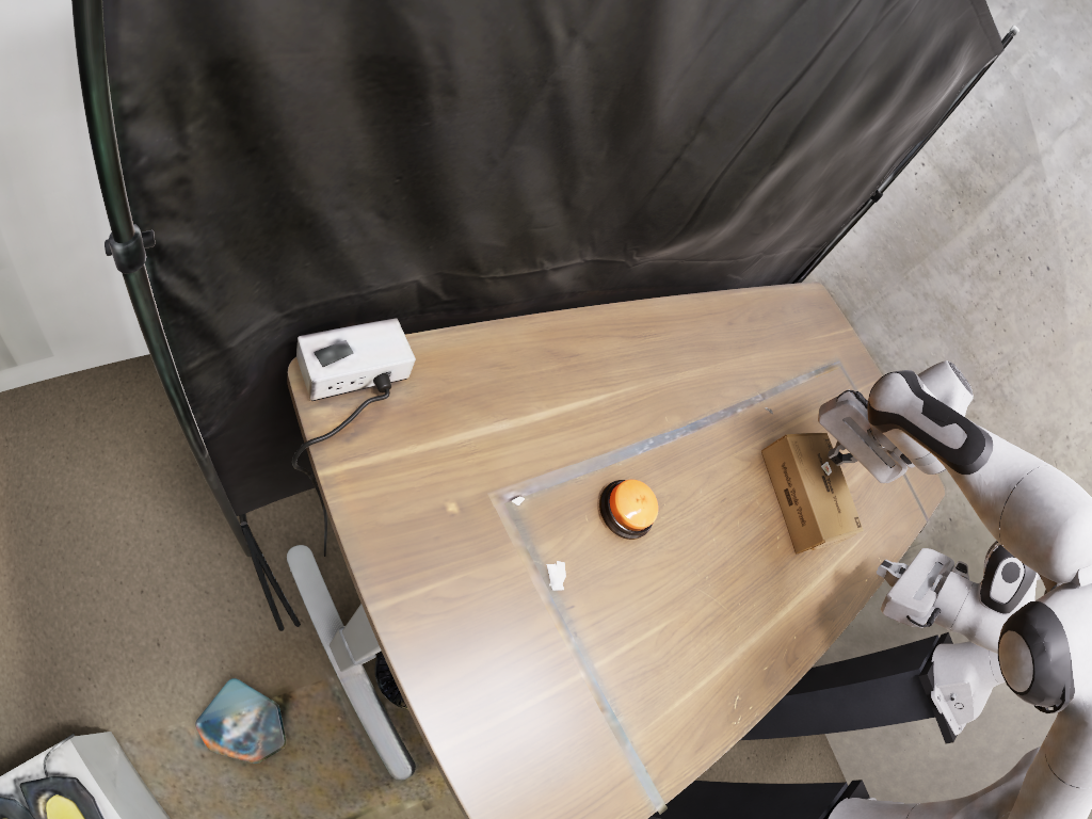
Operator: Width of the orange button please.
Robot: 8.1cm
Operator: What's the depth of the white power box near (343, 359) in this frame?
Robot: 63.9cm
